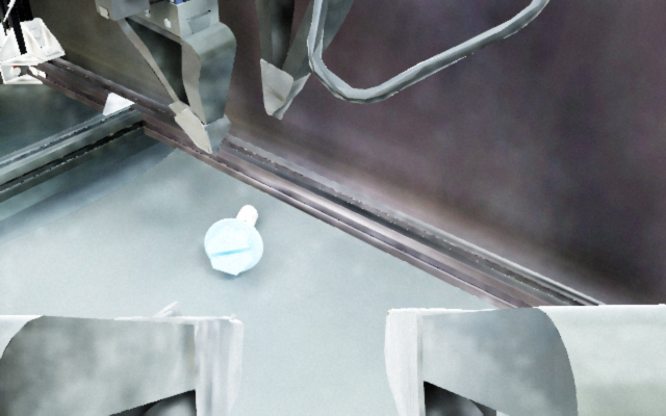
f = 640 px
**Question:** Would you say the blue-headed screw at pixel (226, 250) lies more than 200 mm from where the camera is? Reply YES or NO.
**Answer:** YES.

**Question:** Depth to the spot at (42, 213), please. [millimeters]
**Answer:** Around 417 mm.

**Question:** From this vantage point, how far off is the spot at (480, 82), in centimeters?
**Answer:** Around 33.2 cm.

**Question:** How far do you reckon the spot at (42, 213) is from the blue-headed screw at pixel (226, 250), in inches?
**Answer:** Around 5.7 in.

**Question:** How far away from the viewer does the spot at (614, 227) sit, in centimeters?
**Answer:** Around 32.4 cm.

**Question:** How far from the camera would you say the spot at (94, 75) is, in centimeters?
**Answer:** Around 54.2 cm.

